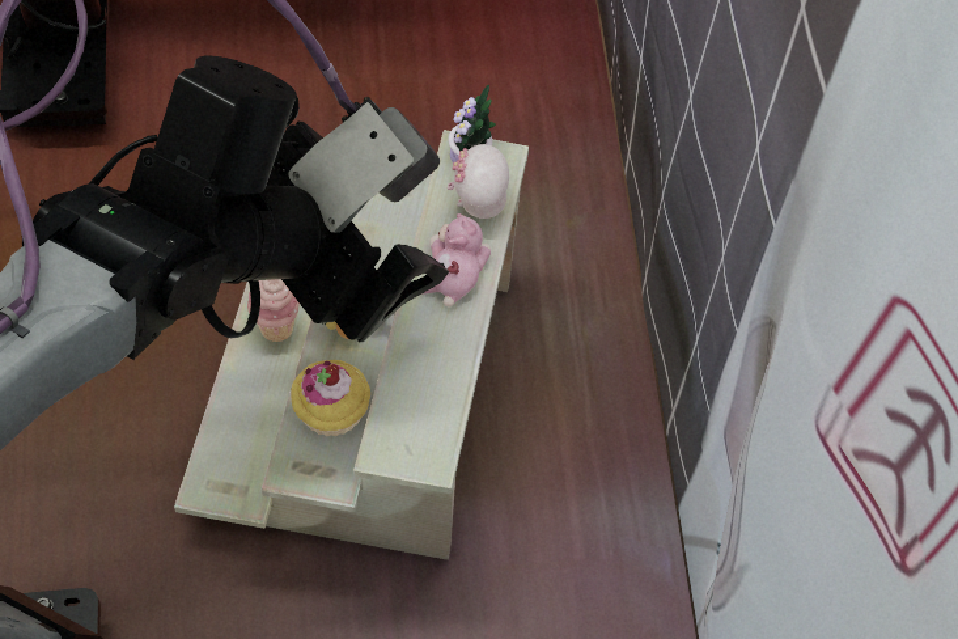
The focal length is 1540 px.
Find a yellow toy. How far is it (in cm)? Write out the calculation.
Pixel: (343, 385)
Endpoints: (305, 369), (358, 422)
Span in the image = sqrt((358 - 305)**2 + (422 - 369)**2) = 75 px
Actual span ~ 5.2 cm
Distance = focal length * actual span / span in the image = 1540 * 5.2 / 75 = 106.8 cm
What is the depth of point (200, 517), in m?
1.165
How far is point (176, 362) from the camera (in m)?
1.224
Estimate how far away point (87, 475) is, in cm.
116.7
